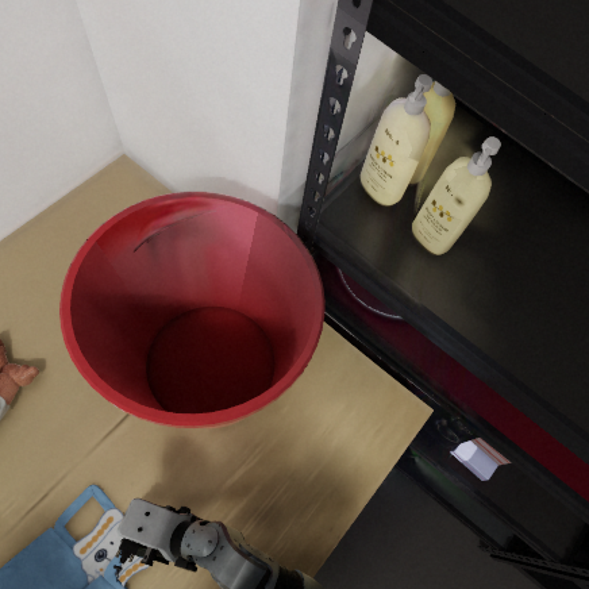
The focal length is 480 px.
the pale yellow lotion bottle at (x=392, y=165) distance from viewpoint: 67.7 cm
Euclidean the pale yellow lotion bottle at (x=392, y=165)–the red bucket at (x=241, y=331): 40.7 cm
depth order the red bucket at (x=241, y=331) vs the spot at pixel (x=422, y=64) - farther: The red bucket at (x=241, y=331)
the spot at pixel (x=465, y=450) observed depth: 110.7 cm
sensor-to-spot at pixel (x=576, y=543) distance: 106.9 cm
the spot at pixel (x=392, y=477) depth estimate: 151.9 cm
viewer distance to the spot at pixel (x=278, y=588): 56.1 cm
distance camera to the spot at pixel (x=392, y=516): 146.6 cm
